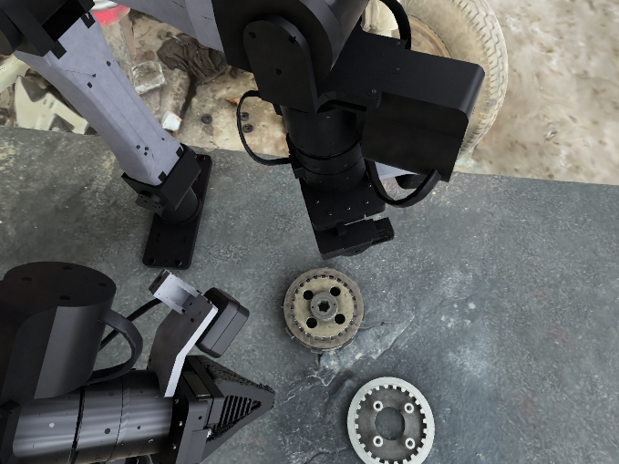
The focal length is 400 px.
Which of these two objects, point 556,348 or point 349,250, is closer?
point 349,250

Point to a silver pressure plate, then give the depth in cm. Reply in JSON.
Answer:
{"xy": [410, 407], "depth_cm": 50.2}

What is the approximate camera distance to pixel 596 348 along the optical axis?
552 millimetres

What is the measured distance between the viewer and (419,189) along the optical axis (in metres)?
0.243

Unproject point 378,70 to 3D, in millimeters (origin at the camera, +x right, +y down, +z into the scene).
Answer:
(40, -92, 223)

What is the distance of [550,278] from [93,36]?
2.127 feet

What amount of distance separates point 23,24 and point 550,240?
0.690 meters

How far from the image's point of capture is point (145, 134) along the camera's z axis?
1.434ft

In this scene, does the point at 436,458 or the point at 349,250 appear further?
the point at 436,458

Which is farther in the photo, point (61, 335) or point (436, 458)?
point (436, 458)

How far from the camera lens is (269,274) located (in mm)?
599

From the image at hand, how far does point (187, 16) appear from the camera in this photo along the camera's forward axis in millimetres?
210

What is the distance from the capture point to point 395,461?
0.494m

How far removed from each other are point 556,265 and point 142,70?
3.611 feet

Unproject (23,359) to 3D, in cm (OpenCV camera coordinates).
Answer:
(-14.5, 6.4, 20.8)

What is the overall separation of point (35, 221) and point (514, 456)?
764mm

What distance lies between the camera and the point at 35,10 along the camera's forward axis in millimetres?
296

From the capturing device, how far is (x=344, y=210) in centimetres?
33.1

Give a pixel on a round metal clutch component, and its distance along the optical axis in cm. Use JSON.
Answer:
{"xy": [323, 272], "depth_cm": 57.2}
